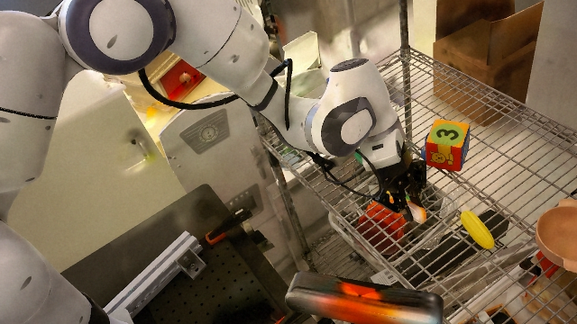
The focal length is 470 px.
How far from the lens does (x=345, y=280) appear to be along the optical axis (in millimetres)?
535

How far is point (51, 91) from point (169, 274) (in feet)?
1.651

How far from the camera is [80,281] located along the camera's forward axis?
3.346 ft

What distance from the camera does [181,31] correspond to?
1.980ft

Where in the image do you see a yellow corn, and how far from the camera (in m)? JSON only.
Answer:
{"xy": [475, 233], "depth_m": 0.899}

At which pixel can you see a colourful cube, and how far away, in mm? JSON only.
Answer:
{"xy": [453, 136], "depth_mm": 1011}

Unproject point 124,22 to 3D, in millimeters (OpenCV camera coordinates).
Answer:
(-176, -151, 505)

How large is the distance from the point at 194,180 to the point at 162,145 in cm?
15.9

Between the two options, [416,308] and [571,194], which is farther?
[571,194]

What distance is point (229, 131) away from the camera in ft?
4.174

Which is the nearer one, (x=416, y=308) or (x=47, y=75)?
(x=416, y=308)

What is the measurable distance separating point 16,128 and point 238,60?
283mm

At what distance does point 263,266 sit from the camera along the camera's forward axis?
941 millimetres

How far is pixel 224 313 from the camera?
0.877 meters

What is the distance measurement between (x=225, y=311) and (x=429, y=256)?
2.561 ft

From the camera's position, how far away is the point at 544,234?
883 millimetres

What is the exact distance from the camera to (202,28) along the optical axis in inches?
24.03

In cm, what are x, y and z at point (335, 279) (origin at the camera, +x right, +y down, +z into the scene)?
(5.4, 13.4, 53.8)

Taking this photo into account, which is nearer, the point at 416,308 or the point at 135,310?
the point at 416,308
